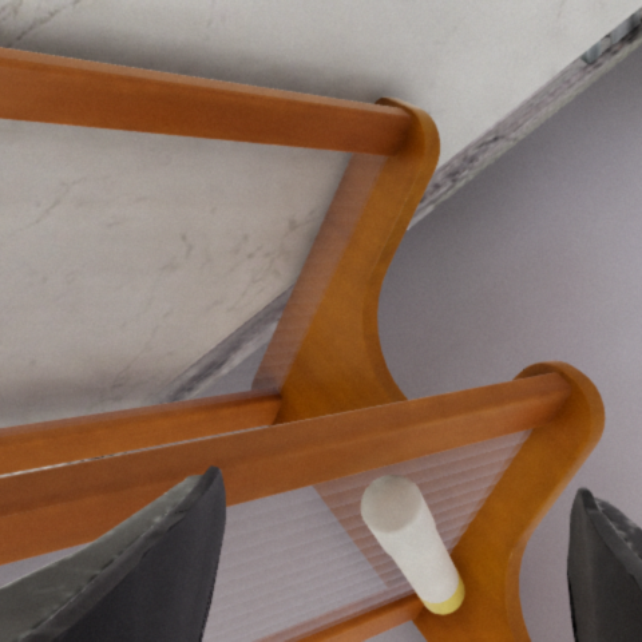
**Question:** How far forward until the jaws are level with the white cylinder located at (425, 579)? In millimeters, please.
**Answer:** 84 millimeters

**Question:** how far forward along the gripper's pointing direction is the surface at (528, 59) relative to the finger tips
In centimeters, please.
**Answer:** 33.9 centimeters

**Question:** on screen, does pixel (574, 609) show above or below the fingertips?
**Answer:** Below

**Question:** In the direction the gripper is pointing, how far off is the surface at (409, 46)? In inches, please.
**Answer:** 11.3 inches

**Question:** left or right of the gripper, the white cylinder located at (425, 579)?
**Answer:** Right

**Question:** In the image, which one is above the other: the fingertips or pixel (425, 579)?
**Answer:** The fingertips

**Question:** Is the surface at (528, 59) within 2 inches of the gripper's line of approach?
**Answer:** No

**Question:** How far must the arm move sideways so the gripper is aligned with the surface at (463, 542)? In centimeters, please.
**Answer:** 2.7 centimeters right

